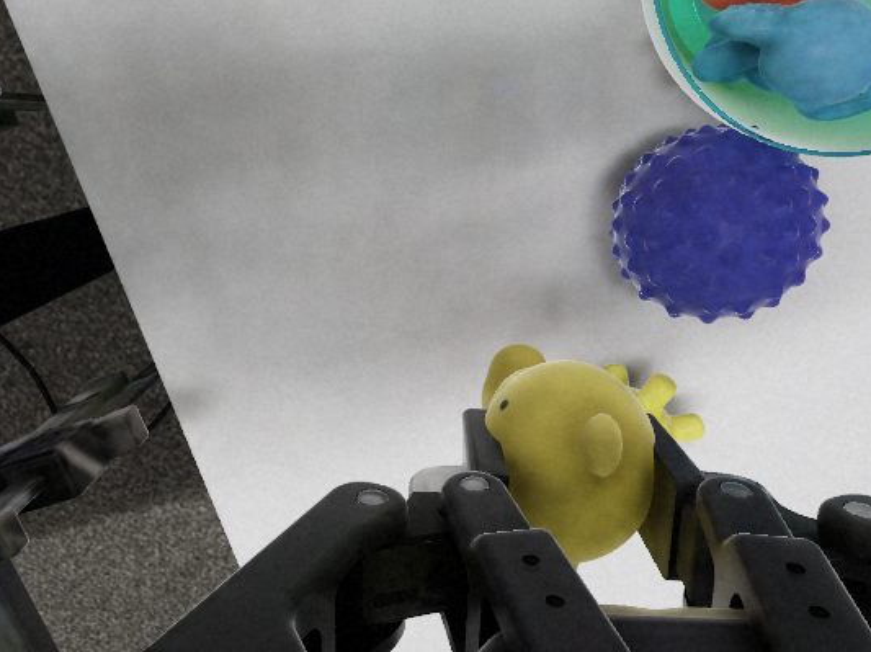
The purple ball seen at (x=763, y=209) lies to the gripper's right.
The Euclidean distance from the gripper fingertips to the light blue toy seen at (x=844, y=58) is 0.176 meters.
The gripper, to aim squarely at the purple ball seen at (x=763, y=209), must move in the image up.
